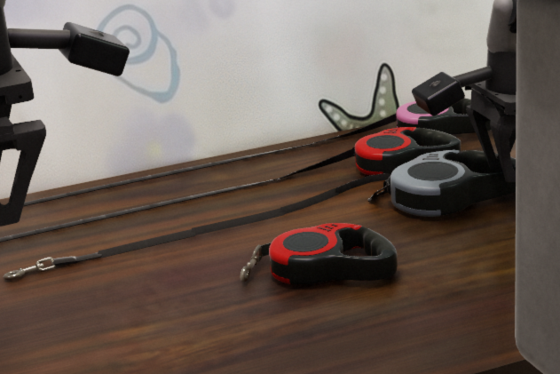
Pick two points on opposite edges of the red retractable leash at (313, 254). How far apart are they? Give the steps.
Actual span ≈ 14.8 cm
Endpoints: (251, 258), (395, 249)
Span in pixels = √((395 - 251)² + (258 - 249)²) = 144 px
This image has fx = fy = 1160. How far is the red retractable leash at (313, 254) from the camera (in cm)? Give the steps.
Depth = focal length · actual span / span in pixels = 1160 · 14.8 / 144 = 119.2 cm
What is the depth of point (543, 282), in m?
0.786
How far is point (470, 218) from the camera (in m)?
1.267
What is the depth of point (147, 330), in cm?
108.7
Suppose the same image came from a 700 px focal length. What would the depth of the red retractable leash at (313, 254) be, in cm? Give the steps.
Depth = focal length · actual span / span in pixels = 700 · 14.8 / 144 = 71.9 cm
